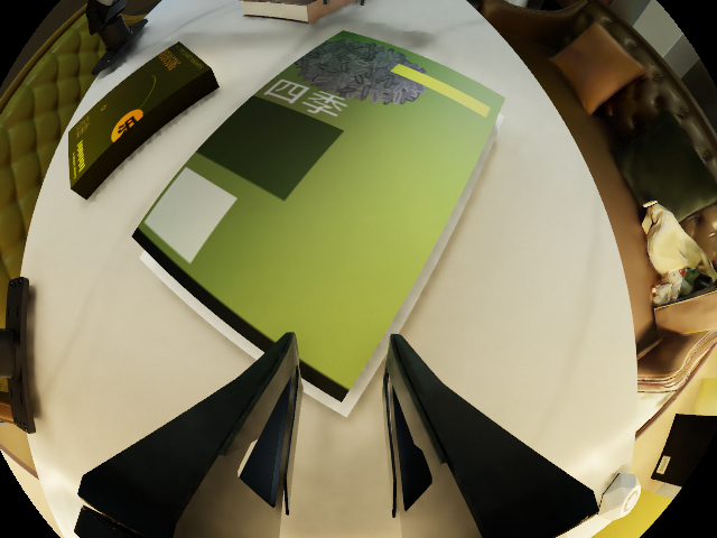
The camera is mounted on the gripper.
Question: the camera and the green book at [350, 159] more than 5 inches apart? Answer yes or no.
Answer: Yes

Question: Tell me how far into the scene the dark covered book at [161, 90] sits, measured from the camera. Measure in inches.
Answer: Roughly 8.5 inches

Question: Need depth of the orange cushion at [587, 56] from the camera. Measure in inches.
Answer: Roughly 24.0 inches

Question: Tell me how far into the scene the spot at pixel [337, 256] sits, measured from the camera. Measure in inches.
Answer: Roughly 5.6 inches

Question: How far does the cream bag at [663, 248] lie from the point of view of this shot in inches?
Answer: Roughly 19.1 inches

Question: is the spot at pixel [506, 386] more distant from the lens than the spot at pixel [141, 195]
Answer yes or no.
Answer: No

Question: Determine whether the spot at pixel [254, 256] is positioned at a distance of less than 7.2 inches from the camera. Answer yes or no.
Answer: Yes

